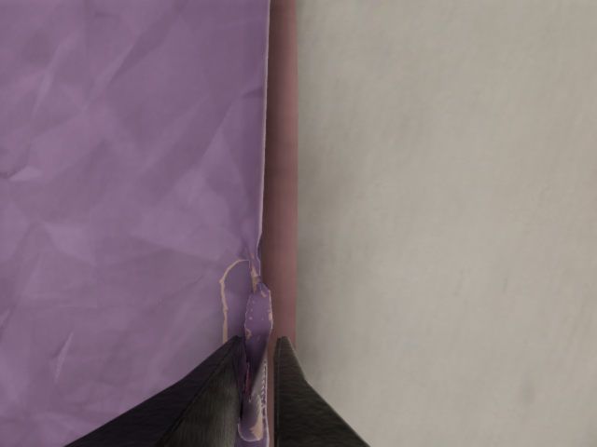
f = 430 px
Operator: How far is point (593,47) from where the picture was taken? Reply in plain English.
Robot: The camera is separated from point (593,47) by 14.1 centimetres.
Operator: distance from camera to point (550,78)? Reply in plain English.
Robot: In camera coordinates, point (550,78) has a depth of 14.2 centimetres.
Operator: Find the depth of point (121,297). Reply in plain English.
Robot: Point (121,297) lies at roughly 13.3 centimetres from the camera.
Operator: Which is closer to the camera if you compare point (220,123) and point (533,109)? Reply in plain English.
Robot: Between point (533,109) and point (220,123), the nearer to the camera turns out to be point (220,123).
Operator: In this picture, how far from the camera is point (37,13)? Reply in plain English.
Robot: The camera's distance to point (37,13) comes out to 13.3 centimetres.
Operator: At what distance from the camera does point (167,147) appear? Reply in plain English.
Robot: From where the picture was taken, point (167,147) is about 12.6 centimetres away.
